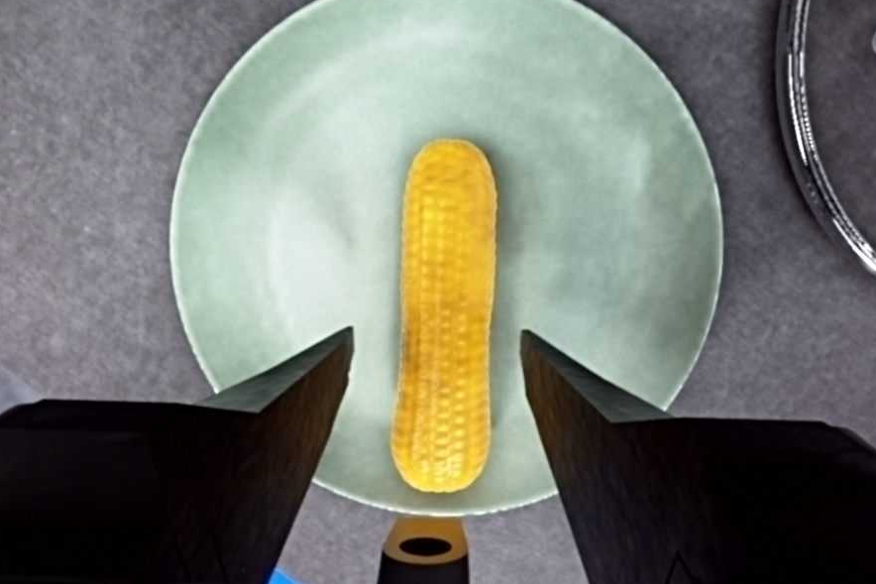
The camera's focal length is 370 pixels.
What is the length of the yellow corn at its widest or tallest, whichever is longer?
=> 0.124 m.
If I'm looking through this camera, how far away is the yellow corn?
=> 0.122 m.
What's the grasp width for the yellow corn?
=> 0.032 m.
